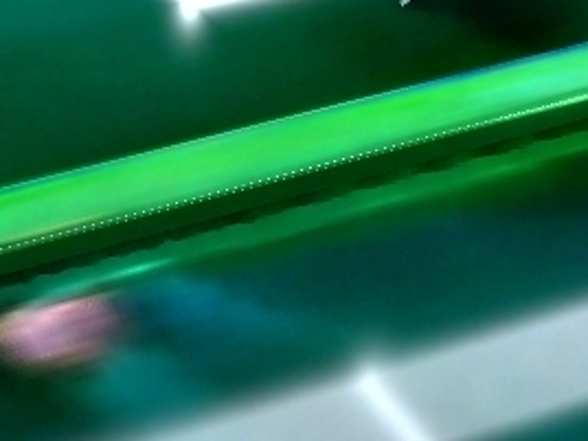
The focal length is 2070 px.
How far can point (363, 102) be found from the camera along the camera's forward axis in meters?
1.351

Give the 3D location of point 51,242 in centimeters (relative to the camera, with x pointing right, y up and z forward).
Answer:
(-14.2, -1.3, 121.1)

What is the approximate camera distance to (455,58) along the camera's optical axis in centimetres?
141.2

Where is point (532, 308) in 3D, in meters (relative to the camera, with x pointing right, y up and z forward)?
(0.139, -0.051, 1.217)

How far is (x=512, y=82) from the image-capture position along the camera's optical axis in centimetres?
138.3

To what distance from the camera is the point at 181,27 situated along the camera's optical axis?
4.659 ft

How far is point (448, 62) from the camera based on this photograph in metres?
1.407

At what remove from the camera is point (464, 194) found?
130.5 cm

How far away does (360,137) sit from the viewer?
4.323 ft

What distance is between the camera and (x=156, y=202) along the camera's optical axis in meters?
1.246

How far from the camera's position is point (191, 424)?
3.660 ft

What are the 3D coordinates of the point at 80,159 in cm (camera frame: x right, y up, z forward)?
(-13.3, 3.8, 128.6)
